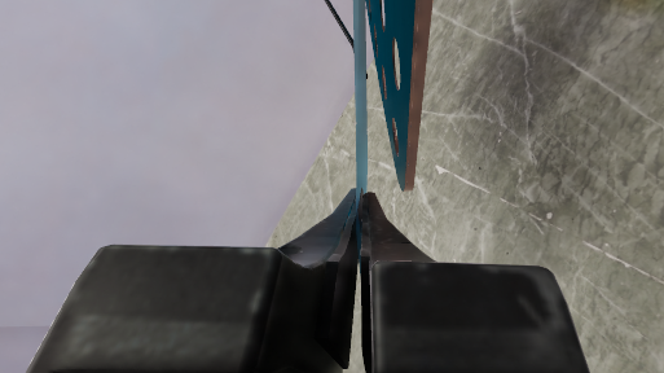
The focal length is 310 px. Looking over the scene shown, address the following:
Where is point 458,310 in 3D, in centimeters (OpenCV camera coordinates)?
(1.3, 1.3, 3.0)

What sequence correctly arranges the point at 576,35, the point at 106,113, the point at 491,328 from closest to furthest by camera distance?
the point at 491,328
the point at 576,35
the point at 106,113

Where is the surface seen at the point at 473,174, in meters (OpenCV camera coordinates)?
(0.202, -0.017, 0.413)

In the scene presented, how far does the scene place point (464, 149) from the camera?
1.426 ft

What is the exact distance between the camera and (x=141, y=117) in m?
0.529

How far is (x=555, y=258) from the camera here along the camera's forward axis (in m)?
0.311

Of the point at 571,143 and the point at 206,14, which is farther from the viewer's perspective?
the point at 206,14

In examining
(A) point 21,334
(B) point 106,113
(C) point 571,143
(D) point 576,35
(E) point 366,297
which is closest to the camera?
(E) point 366,297

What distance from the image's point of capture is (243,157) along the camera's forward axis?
2.075ft

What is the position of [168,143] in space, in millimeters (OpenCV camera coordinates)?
(-254, -69, 562)

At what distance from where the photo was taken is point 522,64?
40.8 centimetres

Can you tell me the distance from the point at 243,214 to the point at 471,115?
0.480m

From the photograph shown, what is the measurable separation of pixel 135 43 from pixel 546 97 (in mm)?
561

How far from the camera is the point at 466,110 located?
45.1 cm

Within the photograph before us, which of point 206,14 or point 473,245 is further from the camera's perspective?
point 206,14

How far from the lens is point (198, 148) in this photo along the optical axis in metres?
0.588

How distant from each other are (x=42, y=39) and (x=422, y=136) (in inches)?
19.96

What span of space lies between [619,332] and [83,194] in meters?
0.707

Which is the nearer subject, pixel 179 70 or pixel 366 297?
pixel 366 297

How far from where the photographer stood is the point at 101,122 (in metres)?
0.509

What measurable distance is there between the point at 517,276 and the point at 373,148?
54.9 cm

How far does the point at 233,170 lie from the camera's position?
634mm

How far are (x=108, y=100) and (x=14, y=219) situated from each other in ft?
0.683
